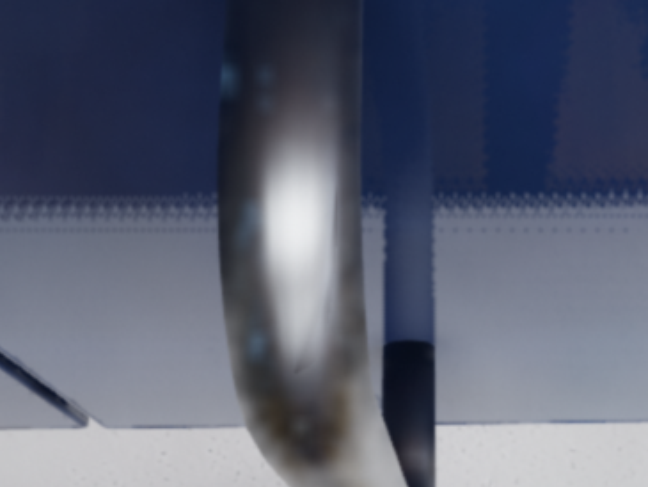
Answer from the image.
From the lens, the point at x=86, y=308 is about 5.7 inches away.
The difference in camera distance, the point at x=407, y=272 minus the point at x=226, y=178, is 2.9 inches.
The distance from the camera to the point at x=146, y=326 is 6.0 inches.
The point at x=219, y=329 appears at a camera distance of 6.0 inches.
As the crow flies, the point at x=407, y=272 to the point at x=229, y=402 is 2.6 inches.
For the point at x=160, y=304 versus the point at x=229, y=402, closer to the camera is the point at x=160, y=304.
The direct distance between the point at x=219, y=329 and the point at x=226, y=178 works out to 3.9 inches.
